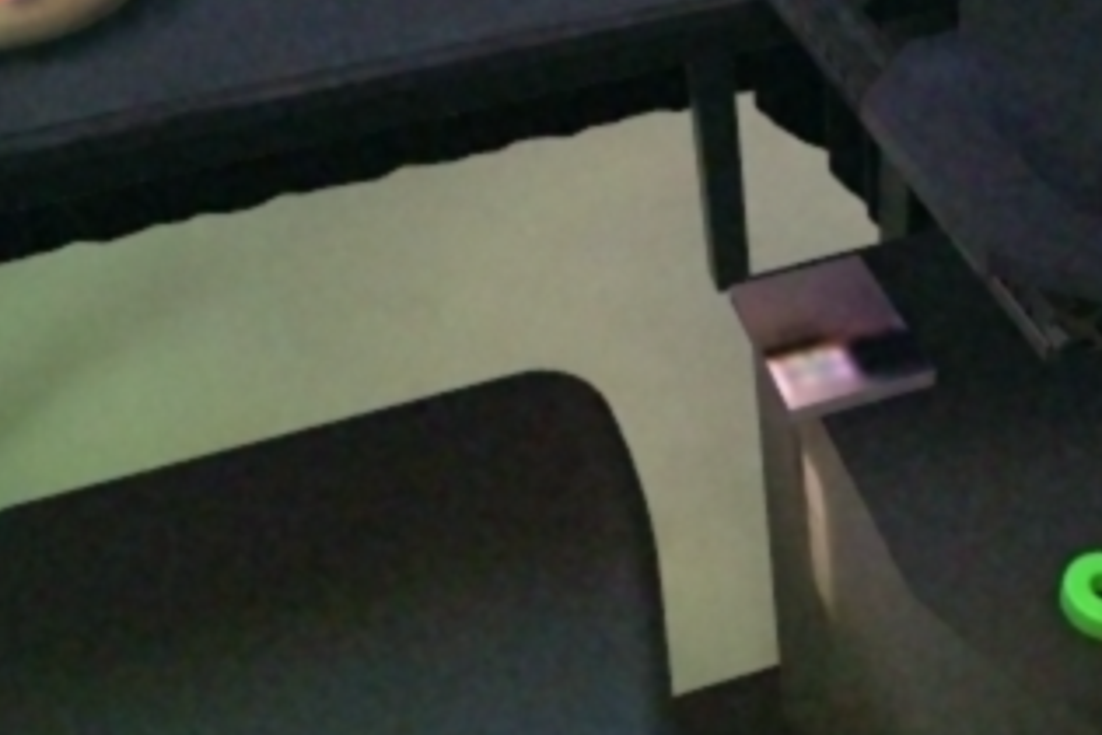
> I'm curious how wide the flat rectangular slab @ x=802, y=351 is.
86 mm
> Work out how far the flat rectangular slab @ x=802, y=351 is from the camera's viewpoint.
613 mm
